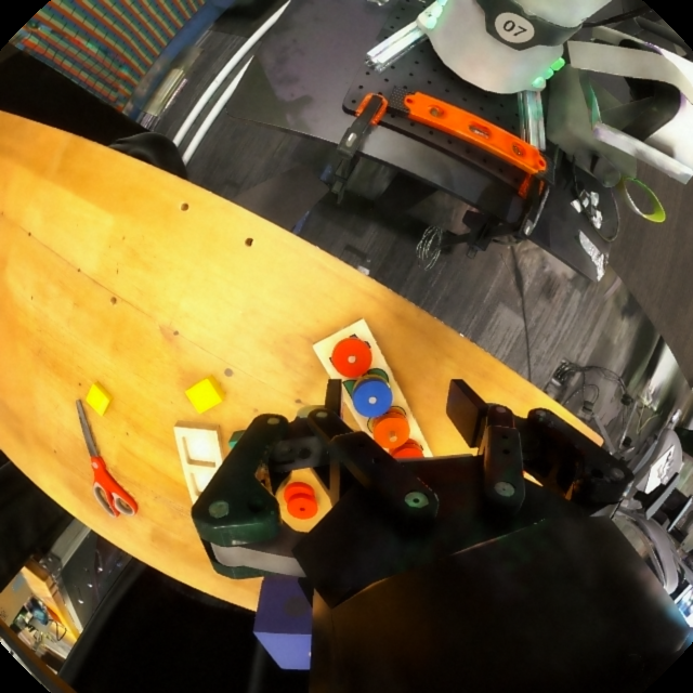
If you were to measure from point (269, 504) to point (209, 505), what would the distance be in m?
0.016

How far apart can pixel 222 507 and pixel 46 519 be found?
750 millimetres

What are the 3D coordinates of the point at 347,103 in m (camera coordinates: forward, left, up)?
(0.296, -0.001, 0.289)

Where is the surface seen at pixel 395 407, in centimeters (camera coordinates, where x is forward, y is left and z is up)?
(30.6, -4.9, -6.1)

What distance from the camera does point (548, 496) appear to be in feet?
0.238

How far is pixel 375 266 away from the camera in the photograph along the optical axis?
112.7 cm

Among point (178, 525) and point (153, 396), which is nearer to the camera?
point (153, 396)

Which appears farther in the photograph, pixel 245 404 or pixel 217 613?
pixel 217 613

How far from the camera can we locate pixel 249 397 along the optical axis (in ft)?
1.022

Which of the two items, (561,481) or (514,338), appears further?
(514,338)

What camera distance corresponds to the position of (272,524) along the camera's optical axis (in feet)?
0.221

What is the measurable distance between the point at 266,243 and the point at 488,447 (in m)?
0.254

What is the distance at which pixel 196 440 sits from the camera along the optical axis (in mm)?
318

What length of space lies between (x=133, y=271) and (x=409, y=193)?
1.940 feet

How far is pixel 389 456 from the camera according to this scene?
8.6cm

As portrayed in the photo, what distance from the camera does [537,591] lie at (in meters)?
0.026

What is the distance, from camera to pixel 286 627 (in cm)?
27.6
